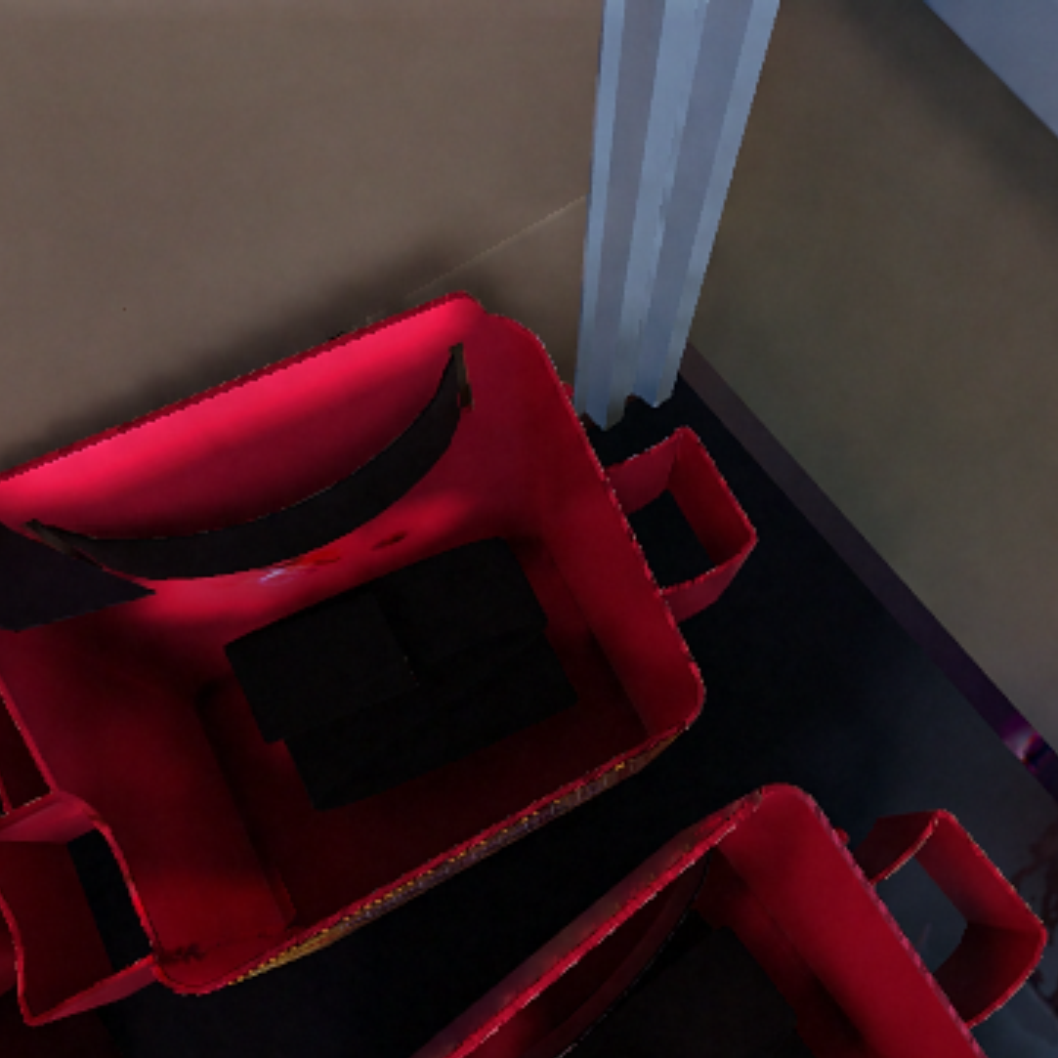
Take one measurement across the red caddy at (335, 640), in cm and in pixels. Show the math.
True size ≈ 13.1 cm
Edges: (232, 381), (433, 885)
Apparent size = √((433 − 232)² + (885 − 381)²) = 543 px
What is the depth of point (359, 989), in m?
0.320
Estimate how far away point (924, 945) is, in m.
0.344
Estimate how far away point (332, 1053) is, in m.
0.313
